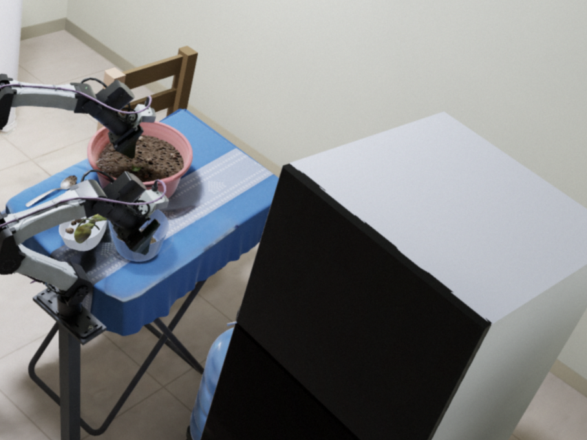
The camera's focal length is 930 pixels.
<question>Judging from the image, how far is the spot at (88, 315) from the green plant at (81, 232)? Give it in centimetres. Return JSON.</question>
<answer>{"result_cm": 25}</answer>
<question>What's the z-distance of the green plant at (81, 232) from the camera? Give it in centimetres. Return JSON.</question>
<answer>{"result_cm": 263}</answer>
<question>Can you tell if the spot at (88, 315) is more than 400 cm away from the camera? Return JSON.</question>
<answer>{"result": false}</answer>
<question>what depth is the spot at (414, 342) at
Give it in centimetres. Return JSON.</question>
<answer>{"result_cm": 180}</answer>
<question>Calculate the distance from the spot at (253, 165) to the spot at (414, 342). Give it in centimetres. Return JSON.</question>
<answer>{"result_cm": 141}</answer>
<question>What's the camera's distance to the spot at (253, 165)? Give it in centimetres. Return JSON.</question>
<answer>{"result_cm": 310}</answer>
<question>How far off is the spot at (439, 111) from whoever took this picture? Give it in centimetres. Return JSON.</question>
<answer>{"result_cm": 386}</answer>
